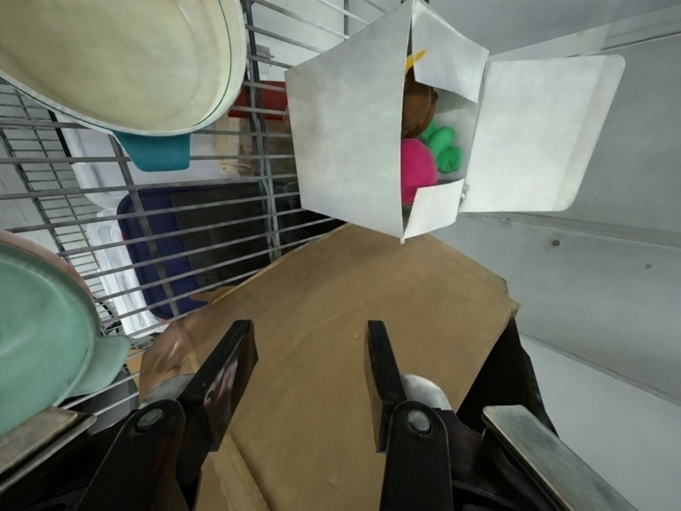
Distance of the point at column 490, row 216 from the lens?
roughly 85.5 centimetres
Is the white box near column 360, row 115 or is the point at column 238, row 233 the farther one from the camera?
the point at column 238, row 233
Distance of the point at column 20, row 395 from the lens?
roughly 13.1 centimetres
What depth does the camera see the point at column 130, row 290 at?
roughly 18.9 centimetres
